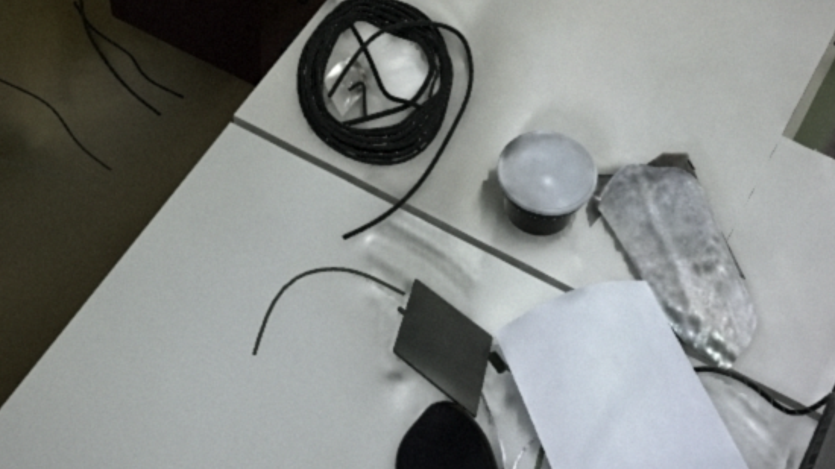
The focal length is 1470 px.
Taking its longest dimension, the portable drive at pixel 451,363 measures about 0.13m.
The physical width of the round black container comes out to 0.11m.
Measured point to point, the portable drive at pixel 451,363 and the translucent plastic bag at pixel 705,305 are 0.30m apart.
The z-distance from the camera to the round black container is 1.68m.
